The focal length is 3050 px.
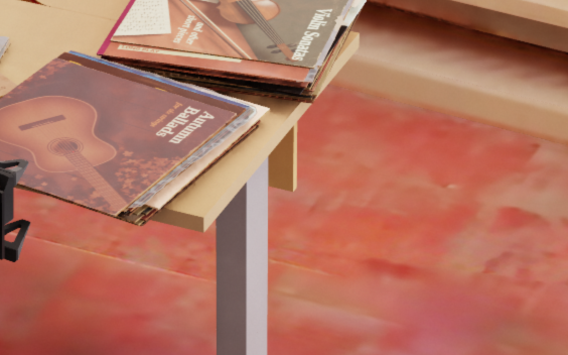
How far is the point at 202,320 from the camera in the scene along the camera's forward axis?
533.8cm

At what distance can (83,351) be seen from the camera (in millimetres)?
5254

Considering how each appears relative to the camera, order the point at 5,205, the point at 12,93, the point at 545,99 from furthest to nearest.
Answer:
the point at 545,99, the point at 12,93, the point at 5,205

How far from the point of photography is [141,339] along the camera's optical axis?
528.7 centimetres

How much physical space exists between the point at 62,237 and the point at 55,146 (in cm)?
130.9

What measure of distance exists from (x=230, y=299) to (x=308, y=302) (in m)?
0.804

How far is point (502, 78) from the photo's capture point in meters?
5.909

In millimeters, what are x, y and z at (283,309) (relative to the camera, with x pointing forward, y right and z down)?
(5370, -1, 231)

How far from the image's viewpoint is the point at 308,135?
5878 mm

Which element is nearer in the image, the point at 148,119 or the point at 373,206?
the point at 148,119

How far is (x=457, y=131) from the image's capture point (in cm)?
589.6

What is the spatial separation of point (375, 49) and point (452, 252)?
622 millimetres

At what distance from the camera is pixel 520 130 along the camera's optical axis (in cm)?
588.9

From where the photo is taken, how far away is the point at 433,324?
533.3 centimetres

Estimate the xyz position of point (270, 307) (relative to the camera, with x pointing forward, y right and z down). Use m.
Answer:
(5.375, -0.024, 0.228)

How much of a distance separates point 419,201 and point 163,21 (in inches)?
48.23

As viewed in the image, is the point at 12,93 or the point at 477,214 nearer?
the point at 12,93

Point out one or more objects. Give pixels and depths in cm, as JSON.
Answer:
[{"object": "red album", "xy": [259, 67], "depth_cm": 445.9}, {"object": "brown guitar album", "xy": [80, 133], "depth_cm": 429.6}, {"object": "violin album", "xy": [198, 17], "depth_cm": 457.8}]
